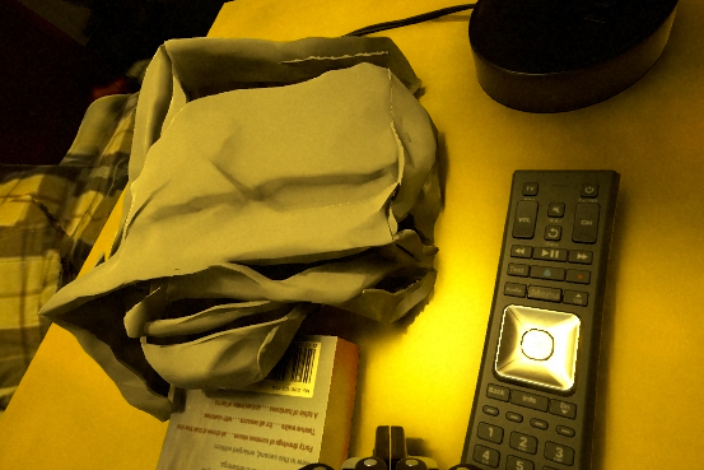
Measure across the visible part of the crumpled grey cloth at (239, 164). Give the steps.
Physical size ≈ 19.6 cm
Edges: (239, 37), (239, 386)
Apparent size = 386 - 37 = 349 px
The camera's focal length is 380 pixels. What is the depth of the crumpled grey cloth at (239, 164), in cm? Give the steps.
Distance from the camera = focal length · physical size / apparent size = 380 · 19.6 / 349 = 21.3 cm
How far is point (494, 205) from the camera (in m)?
0.230
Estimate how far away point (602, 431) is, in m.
0.168
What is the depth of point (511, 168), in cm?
23.5
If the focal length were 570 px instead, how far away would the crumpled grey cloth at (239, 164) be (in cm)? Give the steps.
Distance from the camera = focal length · physical size / apparent size = 570 · 19.6 / 349 = 32.0 cm
